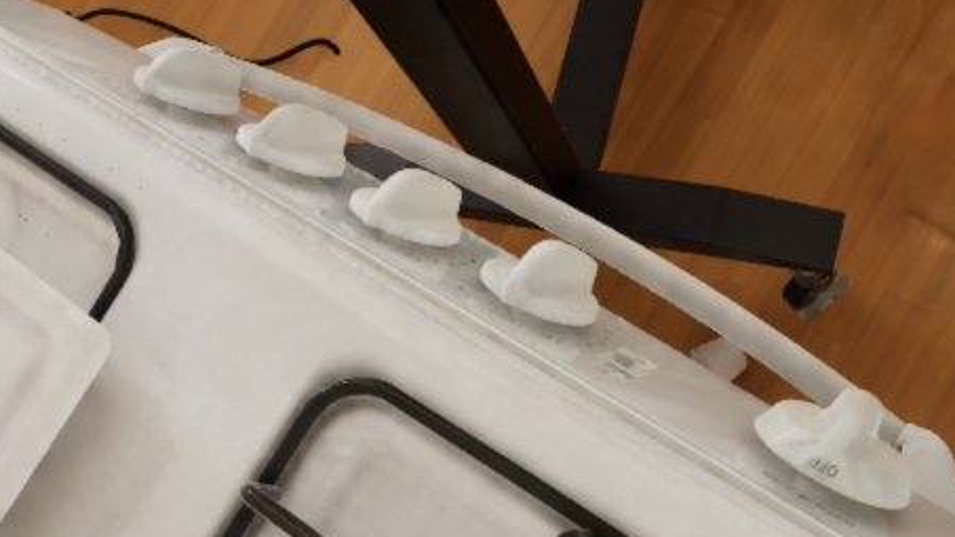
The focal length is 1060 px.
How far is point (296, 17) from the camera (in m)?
1.594
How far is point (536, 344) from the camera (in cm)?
40.1
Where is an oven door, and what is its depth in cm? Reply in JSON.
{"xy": [726, 323], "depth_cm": 51.6}
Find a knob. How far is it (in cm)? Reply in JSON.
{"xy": [856, 453], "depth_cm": 36.3}
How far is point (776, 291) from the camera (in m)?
1.274
